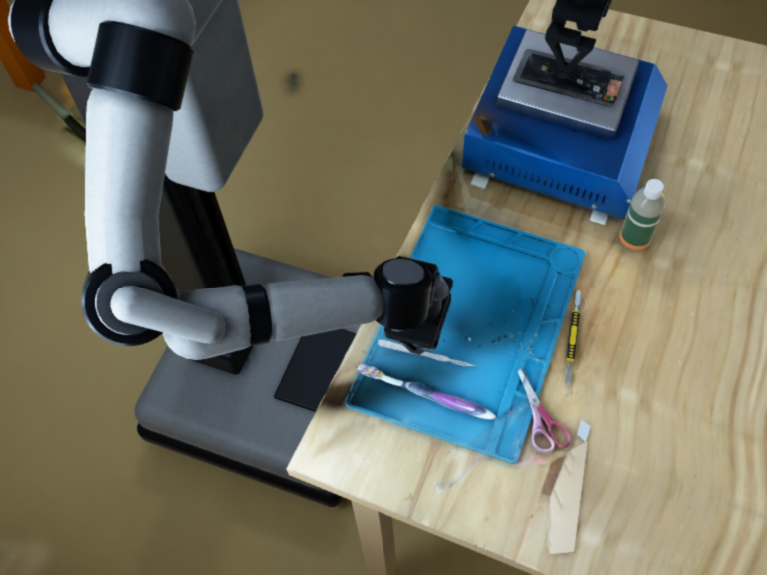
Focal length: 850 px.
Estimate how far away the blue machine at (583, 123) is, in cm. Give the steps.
True size ≈ 26.7 cm
Opposite edges: (483, 92), (649, 144)
Apparent size = √((649 − 483)² + (144 − 92)²) = 174 px
Distance = focal length × true size ÷ apparent size = 850 × 26.7 ÷ 174 = 130.4 cm
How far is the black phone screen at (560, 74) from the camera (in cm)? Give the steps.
True size ≈ 15.8 cm
Opposite edges: (518, 64), (620, 90)
Apparent size = √((620 − 518)² + (90 − 64)²) = 105 px
Distance = focal length × true size ÷ apparent size = 850 × 15.8 ÷ 105 = 127.9 cm
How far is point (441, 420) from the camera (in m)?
1.138
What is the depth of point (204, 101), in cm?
106.9
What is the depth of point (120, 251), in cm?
79.4
